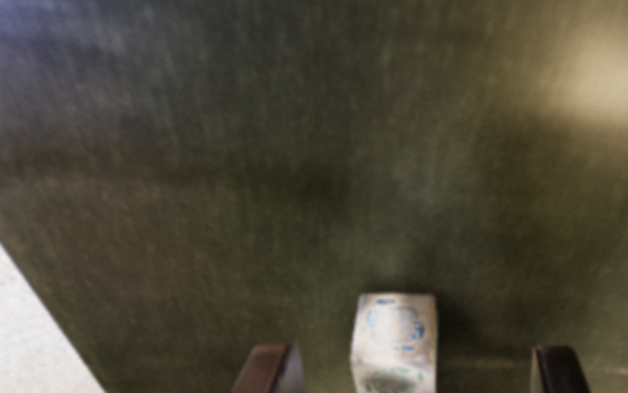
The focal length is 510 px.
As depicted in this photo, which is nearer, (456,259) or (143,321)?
(456,259)

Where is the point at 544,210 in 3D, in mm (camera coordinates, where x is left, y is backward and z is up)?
(-42, -84, -2)

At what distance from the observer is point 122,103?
0.289ft

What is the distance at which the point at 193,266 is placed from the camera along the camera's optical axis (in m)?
0.112

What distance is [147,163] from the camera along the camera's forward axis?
9.5cm

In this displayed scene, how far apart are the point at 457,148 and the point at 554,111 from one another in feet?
0.054

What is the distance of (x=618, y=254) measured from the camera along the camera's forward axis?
3.42 inches

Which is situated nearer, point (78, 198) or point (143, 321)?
point (78, 198)

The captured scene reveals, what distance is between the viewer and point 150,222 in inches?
4.15

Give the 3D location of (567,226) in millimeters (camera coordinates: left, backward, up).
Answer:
(-47, -85, -6)

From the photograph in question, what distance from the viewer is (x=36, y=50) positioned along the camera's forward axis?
8.5 cm

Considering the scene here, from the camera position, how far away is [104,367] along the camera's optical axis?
0.145 meters

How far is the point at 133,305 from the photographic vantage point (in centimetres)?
12.4

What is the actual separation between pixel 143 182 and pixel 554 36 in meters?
0.072
